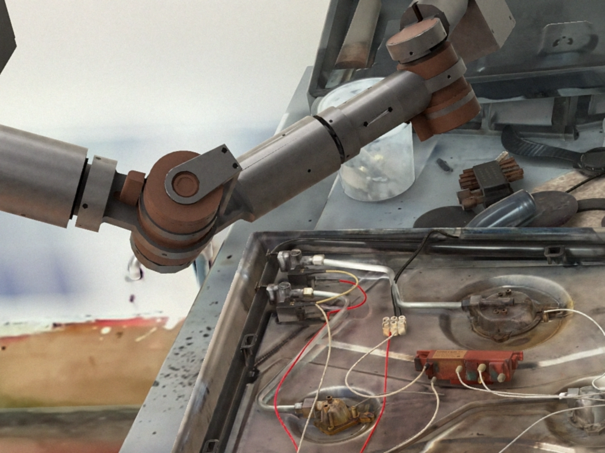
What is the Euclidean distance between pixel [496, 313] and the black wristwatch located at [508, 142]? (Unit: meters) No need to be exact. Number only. 0.4
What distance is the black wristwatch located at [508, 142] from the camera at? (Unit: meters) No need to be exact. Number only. 2.8
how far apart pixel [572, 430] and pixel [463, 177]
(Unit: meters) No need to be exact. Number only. 0.5
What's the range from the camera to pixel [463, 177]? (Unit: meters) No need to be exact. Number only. 2.7
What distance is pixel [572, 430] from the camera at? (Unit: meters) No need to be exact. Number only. 2.3
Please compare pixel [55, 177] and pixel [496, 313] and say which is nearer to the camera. pixel [55, 177]
